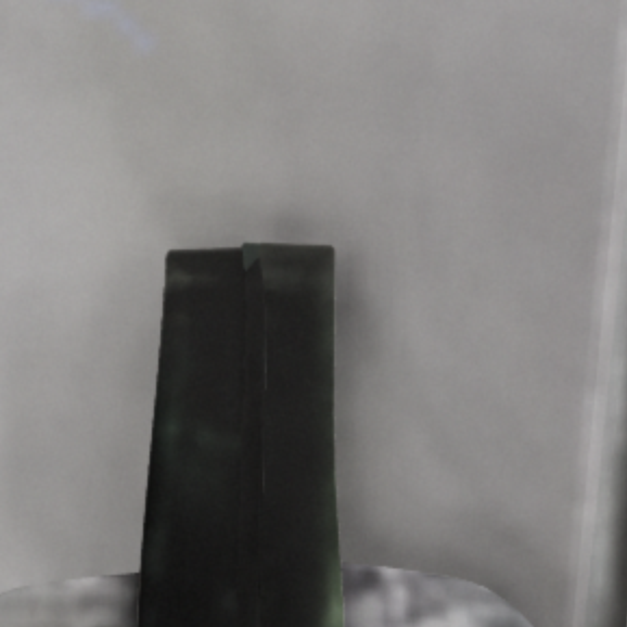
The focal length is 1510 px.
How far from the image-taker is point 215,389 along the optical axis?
95mm

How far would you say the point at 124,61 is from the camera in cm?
12.7

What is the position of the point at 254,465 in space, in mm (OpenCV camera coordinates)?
(-4, 9, 91)

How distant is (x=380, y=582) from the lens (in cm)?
9.0

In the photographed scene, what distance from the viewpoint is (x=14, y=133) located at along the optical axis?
0.14 m

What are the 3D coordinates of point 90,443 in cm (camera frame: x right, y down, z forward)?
(-2.2, 1.3, 15.0)

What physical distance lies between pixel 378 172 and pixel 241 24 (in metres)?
0.02

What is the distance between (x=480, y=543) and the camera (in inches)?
4.37

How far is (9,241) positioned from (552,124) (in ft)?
0.24

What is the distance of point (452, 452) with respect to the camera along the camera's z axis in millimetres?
110

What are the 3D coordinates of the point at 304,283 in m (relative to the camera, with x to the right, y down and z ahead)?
(-0.001, -0.002, 0.103)

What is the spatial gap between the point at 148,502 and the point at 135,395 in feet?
0.17

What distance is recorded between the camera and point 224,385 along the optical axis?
96mm

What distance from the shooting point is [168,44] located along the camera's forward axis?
0.401 feet

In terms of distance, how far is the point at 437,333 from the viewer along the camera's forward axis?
0.11 m
